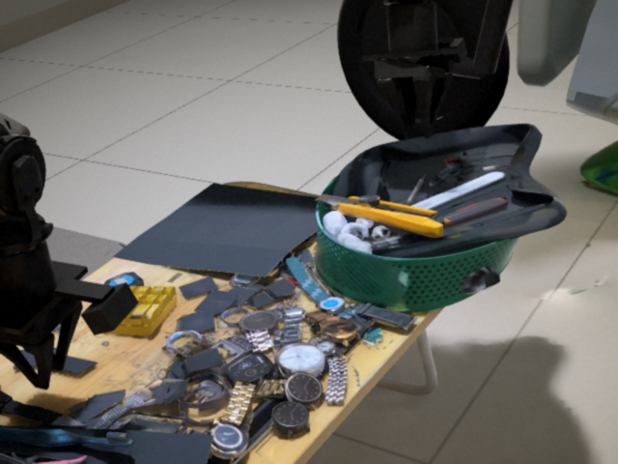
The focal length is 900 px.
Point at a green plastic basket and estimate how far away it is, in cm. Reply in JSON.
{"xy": [368, 270], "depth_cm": 96.2}
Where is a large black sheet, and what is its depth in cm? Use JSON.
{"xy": [214, 239], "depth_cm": 114.8}
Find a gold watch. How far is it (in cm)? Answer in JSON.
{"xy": [235, 439], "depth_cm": 78.2}
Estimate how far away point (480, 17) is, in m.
1.797
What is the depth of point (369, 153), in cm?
114.6
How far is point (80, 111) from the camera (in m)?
2.570
